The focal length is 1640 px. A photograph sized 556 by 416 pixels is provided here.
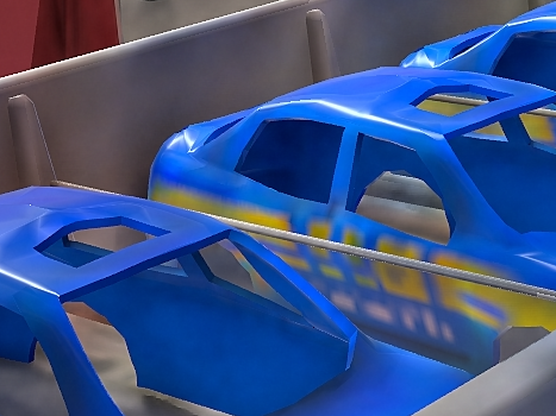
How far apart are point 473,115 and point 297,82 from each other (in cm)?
9.3

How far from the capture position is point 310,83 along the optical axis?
35.3 cm

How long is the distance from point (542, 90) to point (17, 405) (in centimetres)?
10.1

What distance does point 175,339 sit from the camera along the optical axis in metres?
0.249

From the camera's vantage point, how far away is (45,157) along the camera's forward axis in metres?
0.297

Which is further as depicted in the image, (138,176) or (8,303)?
(138,176)

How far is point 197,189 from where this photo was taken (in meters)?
0.291

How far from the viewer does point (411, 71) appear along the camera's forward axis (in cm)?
28.6

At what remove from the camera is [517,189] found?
0.299 metres

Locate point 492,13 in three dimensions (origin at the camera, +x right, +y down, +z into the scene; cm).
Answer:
(5.2, -4.7, 39.8)

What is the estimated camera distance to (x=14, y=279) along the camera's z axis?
0.204m

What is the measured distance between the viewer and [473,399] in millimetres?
155

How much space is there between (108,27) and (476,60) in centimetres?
46.3

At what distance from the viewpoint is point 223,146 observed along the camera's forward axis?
0.289 meters

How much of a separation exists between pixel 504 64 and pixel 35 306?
20.7 cm

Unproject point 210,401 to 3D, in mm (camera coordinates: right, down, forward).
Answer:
(-10, 29, 247)

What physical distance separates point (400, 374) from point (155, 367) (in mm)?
60

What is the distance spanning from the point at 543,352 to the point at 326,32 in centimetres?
19.5

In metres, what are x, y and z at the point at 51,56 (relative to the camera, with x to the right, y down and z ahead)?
(-0.112, -0.075, 0.812)
